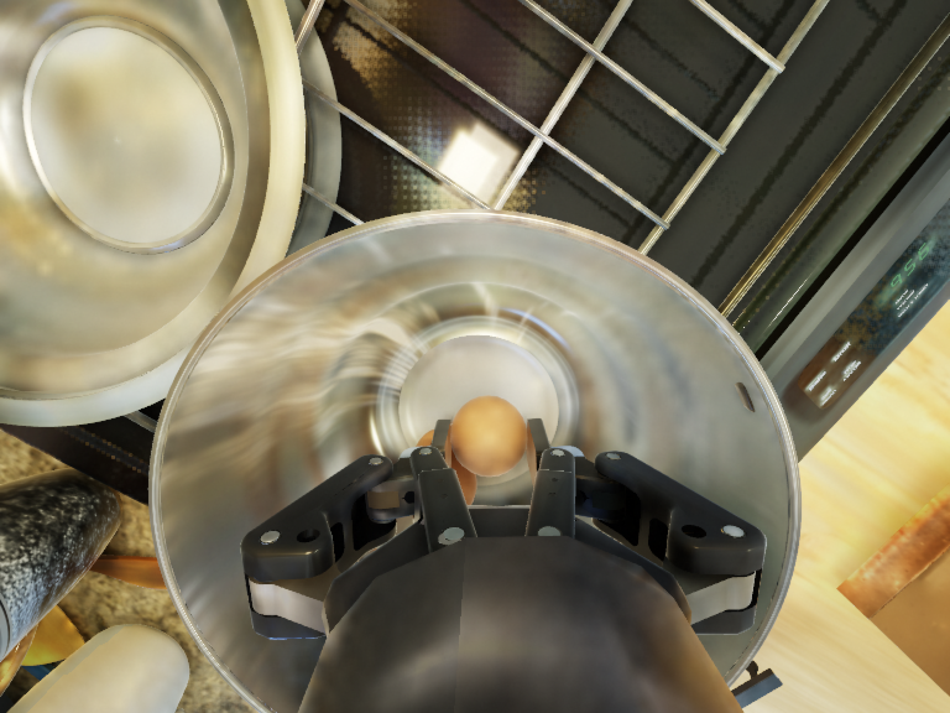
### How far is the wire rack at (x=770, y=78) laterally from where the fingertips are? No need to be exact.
Right: 0.14 metres.

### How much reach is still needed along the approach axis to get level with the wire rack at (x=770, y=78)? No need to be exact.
About 0.04 metres.

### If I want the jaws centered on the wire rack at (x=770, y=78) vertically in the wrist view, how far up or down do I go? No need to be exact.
Up: 0.17 metres.

